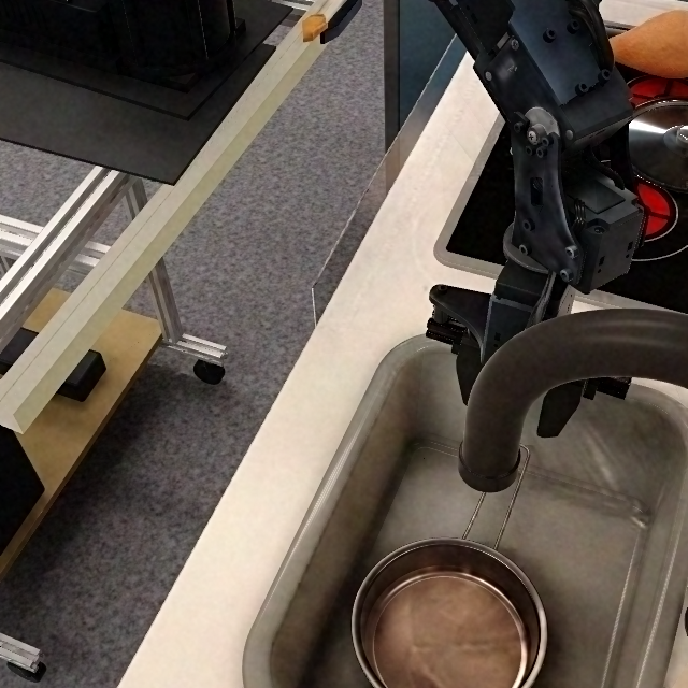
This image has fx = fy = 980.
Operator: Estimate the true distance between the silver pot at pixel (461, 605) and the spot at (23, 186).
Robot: My estimate is 51.4 inches.
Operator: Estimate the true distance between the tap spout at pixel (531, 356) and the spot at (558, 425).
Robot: My estimate is 5.4 inches.
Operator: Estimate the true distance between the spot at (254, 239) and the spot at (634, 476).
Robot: My estimate is 41.0 inches.
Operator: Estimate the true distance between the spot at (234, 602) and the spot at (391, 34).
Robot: My estimate is 27.0 inches.
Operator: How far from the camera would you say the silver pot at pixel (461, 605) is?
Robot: Looks like 20.9 inches.
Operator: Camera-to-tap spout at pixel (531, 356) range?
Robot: The tap spout at pixel (531, 356) sits about 13.7 inches away.
